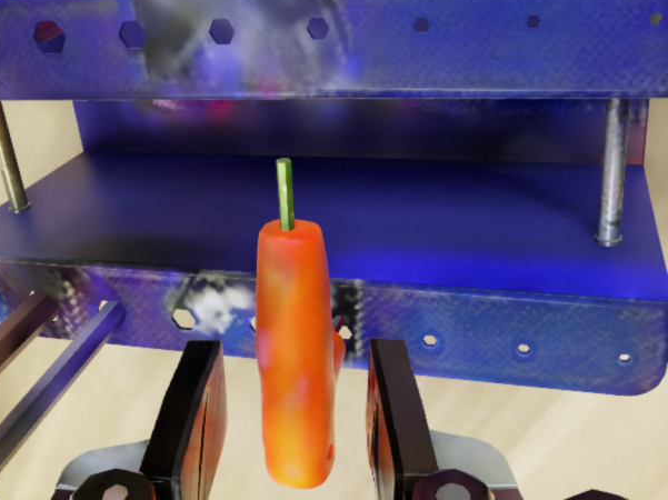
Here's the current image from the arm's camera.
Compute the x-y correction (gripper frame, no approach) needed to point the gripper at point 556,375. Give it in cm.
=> The gripper should go 5.9cm right and 1.3cm down.
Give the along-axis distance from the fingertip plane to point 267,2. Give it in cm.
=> 3.8cm more.
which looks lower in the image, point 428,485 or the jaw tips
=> Point 428,485 is lower in the image.
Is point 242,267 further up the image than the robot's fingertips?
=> Yes.
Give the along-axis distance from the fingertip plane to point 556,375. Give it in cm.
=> 1.8cm more.
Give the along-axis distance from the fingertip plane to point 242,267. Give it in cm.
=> 4.2cm more.
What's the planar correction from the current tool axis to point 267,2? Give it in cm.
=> Shift 0.6cm left and 6.6cm up.
